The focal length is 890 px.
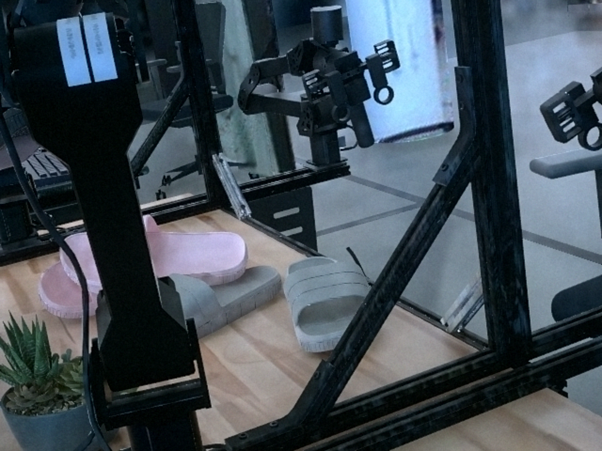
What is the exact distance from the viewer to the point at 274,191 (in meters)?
1.692

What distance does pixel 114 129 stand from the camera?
0.551m

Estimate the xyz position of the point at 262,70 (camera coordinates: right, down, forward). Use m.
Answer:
(-0.079, -0.321, 1.836)

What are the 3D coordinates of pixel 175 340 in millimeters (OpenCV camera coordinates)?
(-97, 89, 684)

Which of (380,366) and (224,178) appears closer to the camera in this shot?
(380,366)

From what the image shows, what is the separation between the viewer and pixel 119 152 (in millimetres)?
568

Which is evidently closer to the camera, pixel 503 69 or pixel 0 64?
pixel 0 64

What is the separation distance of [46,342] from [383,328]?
0.376 metres

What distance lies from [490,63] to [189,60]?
0.865 m

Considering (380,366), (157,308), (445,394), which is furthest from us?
(380,366)

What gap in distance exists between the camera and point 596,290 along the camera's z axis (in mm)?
1715

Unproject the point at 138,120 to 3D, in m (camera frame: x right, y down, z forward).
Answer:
(-0.101, -0.065, 0.551)

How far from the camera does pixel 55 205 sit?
6.232 feet

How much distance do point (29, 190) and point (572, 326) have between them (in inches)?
22.39

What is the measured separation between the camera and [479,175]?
823mm

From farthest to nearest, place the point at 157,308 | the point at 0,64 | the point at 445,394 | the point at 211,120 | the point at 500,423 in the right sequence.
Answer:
the point at 211,120 > the point at 445,394 > the point at 500,423 > the point at 157,308 > the point at 0,64

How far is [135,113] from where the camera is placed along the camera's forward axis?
54.6 cm

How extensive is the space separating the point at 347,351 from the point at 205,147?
88.1cm

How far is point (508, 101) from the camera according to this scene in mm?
816

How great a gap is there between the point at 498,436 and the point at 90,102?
0.460 meters

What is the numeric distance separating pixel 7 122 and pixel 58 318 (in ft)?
1.037

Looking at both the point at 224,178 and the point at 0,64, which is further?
the point at 224,178

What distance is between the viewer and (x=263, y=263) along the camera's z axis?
131.1cm
